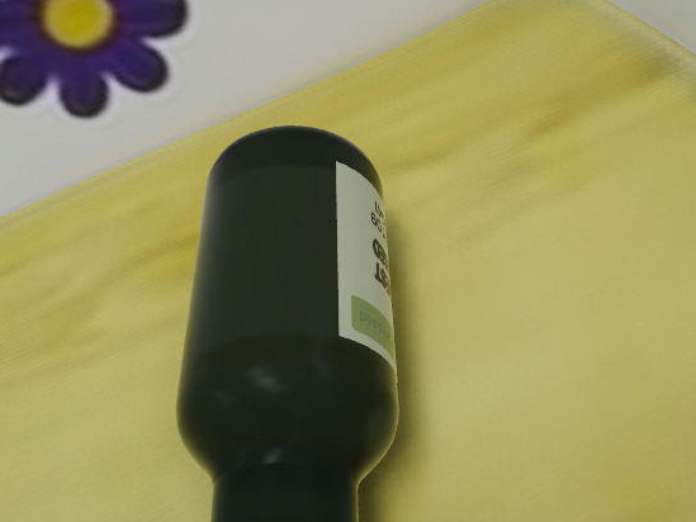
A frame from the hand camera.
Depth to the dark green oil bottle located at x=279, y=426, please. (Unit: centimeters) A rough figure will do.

12 cm.

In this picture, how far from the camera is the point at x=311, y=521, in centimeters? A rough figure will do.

12 cm.

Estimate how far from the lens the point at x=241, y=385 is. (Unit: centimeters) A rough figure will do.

13 cm.

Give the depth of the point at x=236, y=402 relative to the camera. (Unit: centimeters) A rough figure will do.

13 cm.

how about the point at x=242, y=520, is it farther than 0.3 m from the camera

No.

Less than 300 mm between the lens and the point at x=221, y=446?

Yes.

